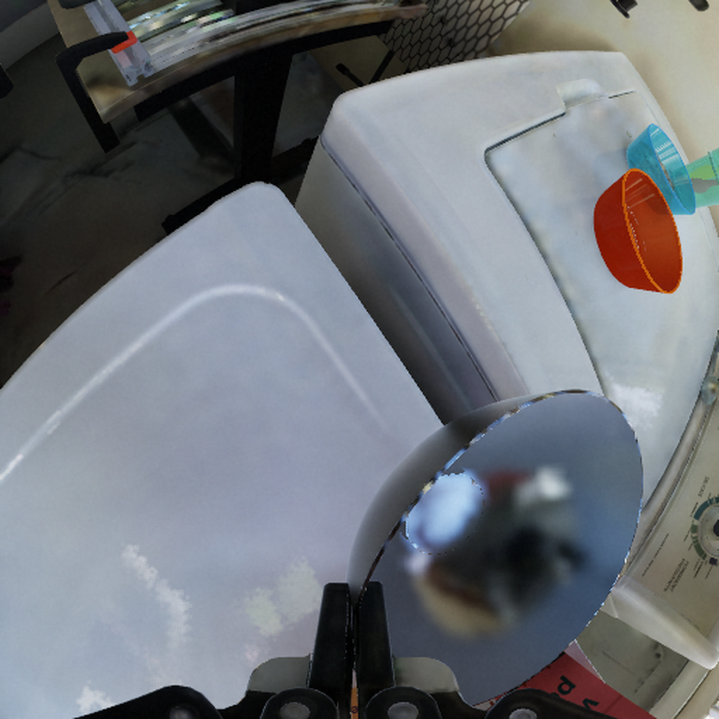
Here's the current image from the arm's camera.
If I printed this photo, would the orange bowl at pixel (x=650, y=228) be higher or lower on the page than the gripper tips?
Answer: higher
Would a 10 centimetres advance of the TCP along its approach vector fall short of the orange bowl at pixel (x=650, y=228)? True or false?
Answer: true
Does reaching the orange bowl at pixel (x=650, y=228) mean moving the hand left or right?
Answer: right
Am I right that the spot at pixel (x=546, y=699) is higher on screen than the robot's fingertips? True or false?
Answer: false
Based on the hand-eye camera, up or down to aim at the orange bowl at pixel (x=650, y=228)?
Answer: up
